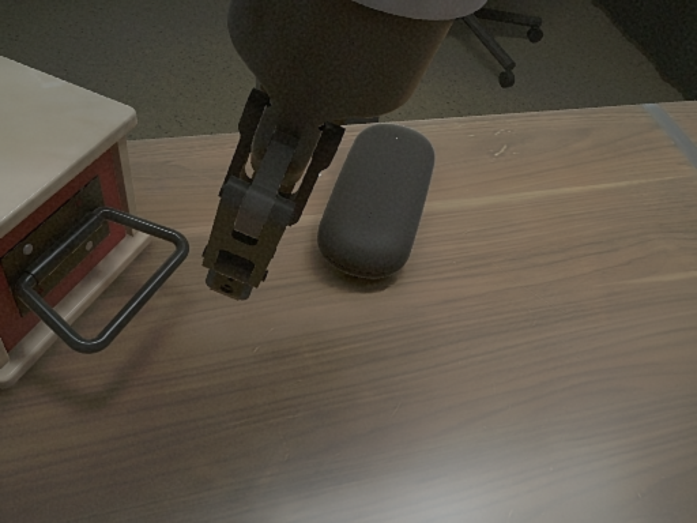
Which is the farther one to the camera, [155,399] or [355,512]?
[155,399]

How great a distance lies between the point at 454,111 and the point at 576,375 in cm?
181.7

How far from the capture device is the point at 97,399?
0.40m

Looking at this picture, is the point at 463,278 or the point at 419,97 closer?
the point at 463,278

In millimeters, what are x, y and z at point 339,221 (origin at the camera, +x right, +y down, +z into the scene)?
(-6, -28, 478)

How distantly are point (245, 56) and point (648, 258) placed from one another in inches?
16.55

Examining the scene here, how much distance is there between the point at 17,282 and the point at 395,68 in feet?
0.87

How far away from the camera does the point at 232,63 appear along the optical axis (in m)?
2.20

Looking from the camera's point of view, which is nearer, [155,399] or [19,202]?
[19,202]

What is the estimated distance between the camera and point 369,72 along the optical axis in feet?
0.72

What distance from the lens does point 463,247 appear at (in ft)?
1.72

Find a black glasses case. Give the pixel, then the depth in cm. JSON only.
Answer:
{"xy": [384, 206], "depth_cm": 49.1}

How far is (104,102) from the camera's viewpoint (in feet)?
1.35

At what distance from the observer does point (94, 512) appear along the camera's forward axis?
1.175 feet

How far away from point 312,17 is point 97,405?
0.28m

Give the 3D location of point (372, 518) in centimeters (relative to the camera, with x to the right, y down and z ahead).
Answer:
(1.3, 14.1, 37.4)

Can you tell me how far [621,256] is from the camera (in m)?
0.54

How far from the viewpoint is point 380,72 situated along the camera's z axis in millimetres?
222
